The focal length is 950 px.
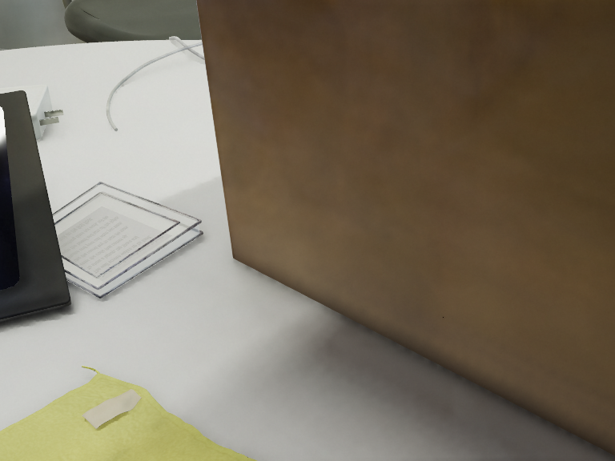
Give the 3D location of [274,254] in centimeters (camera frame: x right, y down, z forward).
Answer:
(-2.4, 1.8, 68.3)

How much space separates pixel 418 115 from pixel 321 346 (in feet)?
0.580

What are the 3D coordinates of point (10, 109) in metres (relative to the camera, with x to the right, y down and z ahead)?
(-0.237, -0.097, 0.760)

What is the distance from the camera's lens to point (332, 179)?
60.1 centimetres

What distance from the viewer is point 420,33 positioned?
1.643 ft

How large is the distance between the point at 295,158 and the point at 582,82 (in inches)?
9.01

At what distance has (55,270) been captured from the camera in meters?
0.684

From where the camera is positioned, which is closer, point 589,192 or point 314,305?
point 589,192

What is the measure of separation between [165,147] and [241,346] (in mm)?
356

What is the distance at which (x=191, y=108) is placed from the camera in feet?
3.349

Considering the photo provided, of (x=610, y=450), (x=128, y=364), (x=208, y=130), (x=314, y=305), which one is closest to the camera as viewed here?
(x=610, y=450)

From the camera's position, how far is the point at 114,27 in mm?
1930

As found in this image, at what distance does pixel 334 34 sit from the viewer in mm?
549

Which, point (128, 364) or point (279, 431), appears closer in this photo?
point (279, 431)

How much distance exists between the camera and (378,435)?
538mm

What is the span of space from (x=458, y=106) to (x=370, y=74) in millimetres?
64

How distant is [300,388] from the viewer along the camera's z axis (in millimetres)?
581
